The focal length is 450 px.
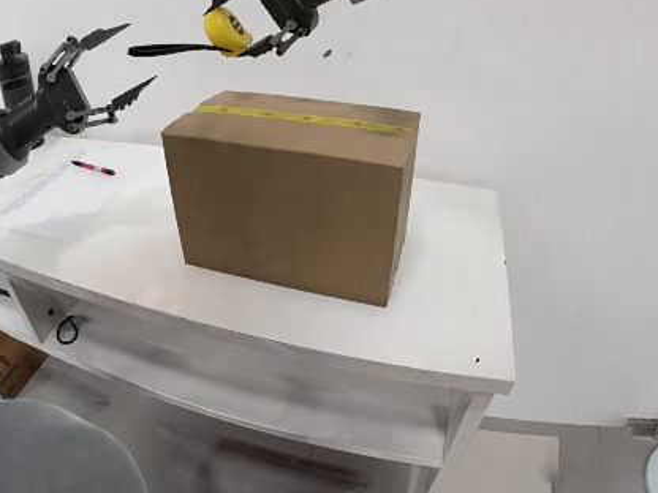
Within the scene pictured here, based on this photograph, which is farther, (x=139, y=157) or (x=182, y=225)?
(x=139, y=157)

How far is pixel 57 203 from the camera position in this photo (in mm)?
673

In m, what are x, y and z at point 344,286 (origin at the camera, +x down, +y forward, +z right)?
(0.045, 0.502, 0.017)

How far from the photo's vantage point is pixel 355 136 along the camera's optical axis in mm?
443

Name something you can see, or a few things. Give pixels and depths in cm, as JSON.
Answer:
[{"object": "brown cardboard box", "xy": [242, 176], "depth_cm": 45.3}, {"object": "yellow tape measure", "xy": [223, 38], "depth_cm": 45.1}]

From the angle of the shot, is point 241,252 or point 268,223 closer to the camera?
point 268,223

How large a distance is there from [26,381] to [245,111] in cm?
123.4

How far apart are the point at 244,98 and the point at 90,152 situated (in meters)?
0.49

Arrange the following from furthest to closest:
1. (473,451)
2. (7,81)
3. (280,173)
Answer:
(473,451) > (7,81) > (280,173)

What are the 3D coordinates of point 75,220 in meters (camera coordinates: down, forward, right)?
(-0.036, 0.632, -0.400)

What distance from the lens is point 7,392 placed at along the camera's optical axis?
42.29 inches

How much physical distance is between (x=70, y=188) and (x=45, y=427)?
706 mm

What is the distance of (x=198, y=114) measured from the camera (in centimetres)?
48.6

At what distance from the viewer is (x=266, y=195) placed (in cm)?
45.9

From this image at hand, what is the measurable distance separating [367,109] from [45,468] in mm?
480

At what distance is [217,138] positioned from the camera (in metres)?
0.44

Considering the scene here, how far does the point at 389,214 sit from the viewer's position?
430 mm

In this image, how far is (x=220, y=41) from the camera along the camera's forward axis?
453mm
